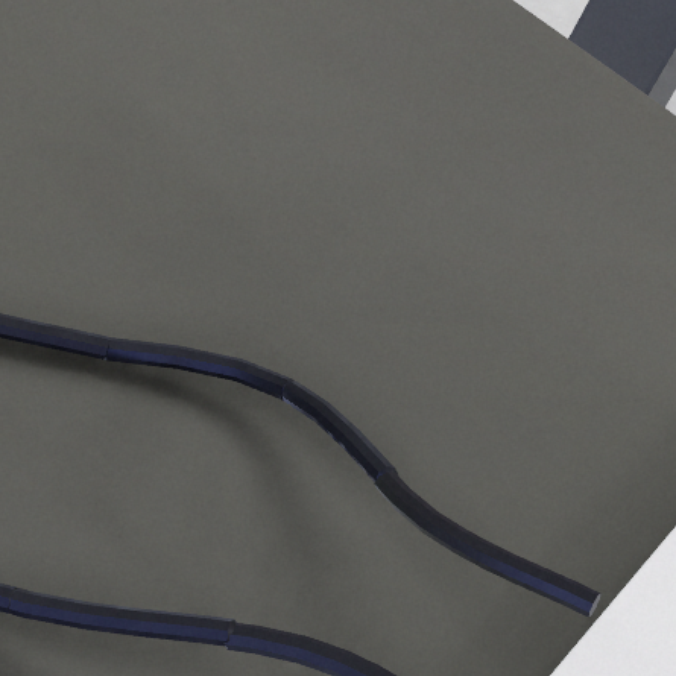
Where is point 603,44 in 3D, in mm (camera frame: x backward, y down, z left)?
(-1312, -175, -159)

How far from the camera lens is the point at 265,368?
0.41 meters

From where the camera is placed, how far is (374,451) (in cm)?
38.2

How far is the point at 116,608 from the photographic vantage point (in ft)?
1.13

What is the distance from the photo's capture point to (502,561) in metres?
0.36

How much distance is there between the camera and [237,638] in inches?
13.30

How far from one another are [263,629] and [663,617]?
0.10 m

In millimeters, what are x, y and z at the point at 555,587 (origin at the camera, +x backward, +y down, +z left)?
(-355, 40, -35)

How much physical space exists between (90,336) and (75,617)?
0.07 metres

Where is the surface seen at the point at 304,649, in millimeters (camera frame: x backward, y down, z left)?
(-334, 48, 5)

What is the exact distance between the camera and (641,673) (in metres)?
0.39

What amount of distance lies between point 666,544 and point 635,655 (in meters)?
0.03

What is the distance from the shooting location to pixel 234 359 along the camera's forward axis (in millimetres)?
410

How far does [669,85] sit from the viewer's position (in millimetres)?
1350

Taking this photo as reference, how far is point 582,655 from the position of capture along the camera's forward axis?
38.9cm
